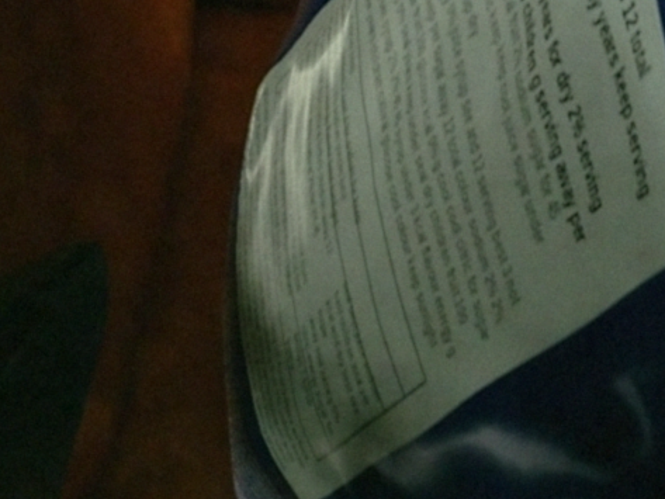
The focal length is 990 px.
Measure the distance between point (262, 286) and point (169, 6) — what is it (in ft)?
0.82

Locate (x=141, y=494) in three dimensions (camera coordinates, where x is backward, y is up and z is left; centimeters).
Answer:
(-26.7, -6.4, 5.0)

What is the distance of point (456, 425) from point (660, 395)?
24 mm

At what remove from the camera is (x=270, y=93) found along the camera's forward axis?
4.95 inches

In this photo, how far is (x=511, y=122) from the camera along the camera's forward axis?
72 millimetres

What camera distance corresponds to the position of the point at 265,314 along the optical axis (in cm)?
11.6

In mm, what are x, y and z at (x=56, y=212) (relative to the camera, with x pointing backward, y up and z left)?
(-269, 10, 73)

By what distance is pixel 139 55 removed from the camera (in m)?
0.32

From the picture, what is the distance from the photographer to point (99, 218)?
11.32 inches

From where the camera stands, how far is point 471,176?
0.08 meters

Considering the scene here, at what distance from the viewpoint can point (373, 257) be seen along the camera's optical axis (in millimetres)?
91

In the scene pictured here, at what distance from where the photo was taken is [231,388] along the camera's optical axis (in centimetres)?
13.4

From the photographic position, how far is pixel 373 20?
0.09m

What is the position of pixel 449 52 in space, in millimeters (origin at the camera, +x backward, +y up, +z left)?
(-81, 16, -10)
